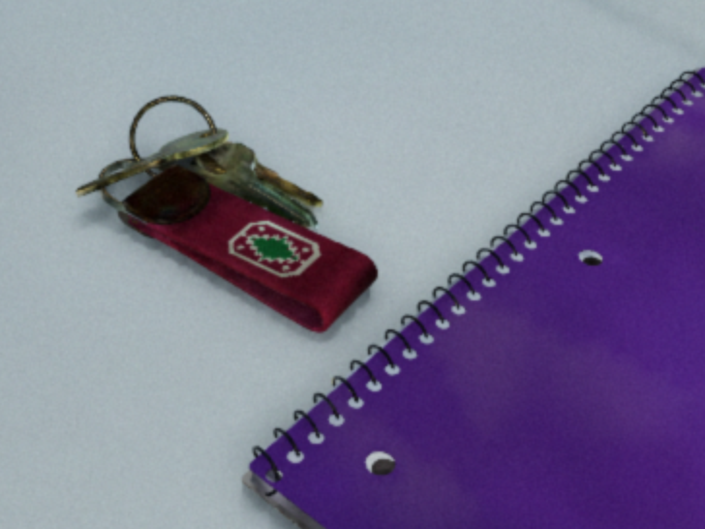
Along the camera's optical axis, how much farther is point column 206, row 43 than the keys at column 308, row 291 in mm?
116
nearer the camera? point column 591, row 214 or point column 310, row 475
point column 310, row 475
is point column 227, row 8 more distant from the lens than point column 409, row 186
Yep
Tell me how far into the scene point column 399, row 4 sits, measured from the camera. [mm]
449
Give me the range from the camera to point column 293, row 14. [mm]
436
